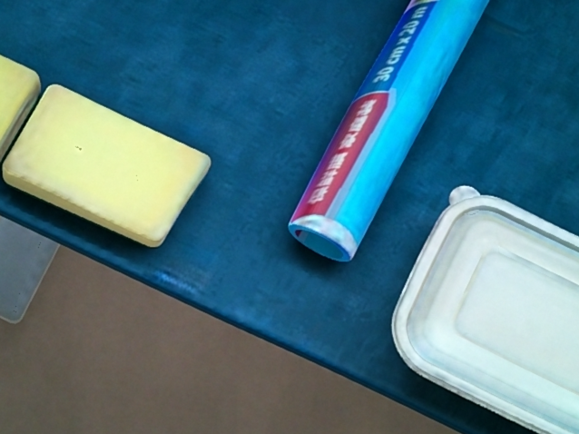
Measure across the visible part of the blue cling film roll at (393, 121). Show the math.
Real size ≈ 4.8 cm
Edges: (353, 99), (417, 134)
Size in pixels = √((417 − 353)² + (134 − 99)²) = 73 px
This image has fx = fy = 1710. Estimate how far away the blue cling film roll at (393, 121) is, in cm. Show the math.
Depth = focal length × real size / size in pixels = 1710 × 4.8 / 73 = 112.4 cm
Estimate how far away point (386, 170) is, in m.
1.091
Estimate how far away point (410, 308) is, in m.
1.048
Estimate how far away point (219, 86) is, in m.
1.131
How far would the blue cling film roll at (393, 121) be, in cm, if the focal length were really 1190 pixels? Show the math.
Depth = focal length × real size / size in pixels = 1190 × 4.8 / 73 = 78.2 cm
